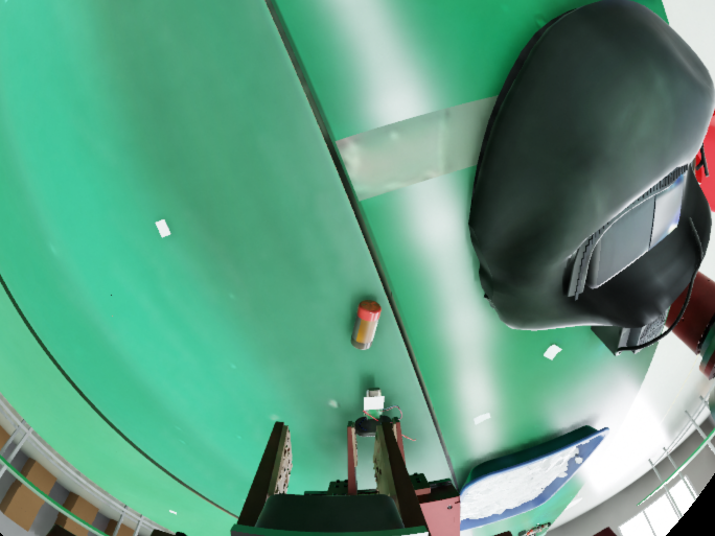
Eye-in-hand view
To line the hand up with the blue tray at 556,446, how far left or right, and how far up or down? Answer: Right 31.1 cm and down 22.6 cm
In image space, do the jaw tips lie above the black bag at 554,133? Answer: No
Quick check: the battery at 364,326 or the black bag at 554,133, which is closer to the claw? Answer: The battery
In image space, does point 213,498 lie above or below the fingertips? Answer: Below
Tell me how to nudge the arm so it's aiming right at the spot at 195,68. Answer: Left 8.4 cm and up 18.5 cm
